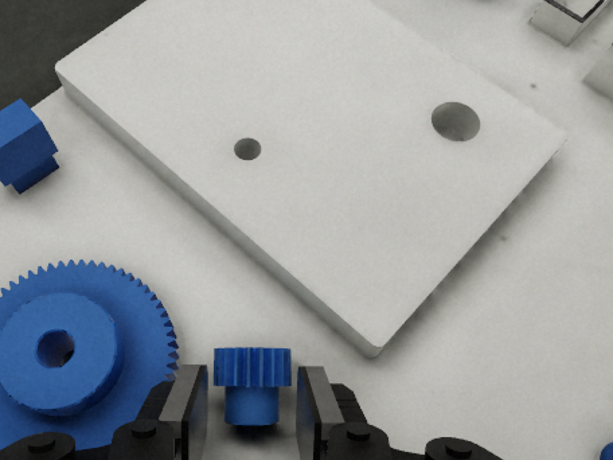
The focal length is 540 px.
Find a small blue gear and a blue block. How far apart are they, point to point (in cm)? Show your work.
Small blue gear: at (237, 367), depth: about 14.6 cm
Blue block: at (12, 158), depth: about 17.3 cm
Gap across the image: about 9.5 cm
Depth gap = 17.3 - 14.6 = 2.7 cm
Distance = sqrt(gap across the image^2 + depth gap^2) = sqrt(9.5^2 + 2.7^2) = 9.9 cm
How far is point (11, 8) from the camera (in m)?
0.232
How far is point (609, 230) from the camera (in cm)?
18.9
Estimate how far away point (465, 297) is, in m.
0.178
